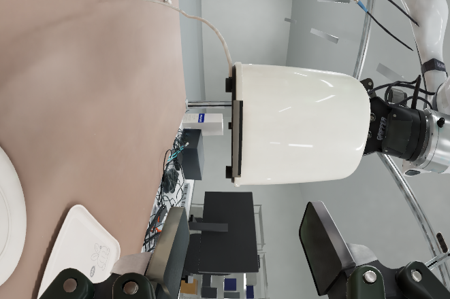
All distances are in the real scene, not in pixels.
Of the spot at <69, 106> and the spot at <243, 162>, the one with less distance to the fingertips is the spot at <243, 162>.
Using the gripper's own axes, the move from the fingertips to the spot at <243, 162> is 6 mm right, 20 mm down and 89 mm forward.
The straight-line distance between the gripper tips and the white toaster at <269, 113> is 98 mm.
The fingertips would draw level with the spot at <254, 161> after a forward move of 89 mm.
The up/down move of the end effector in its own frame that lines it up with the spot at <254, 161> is 19 mm down.
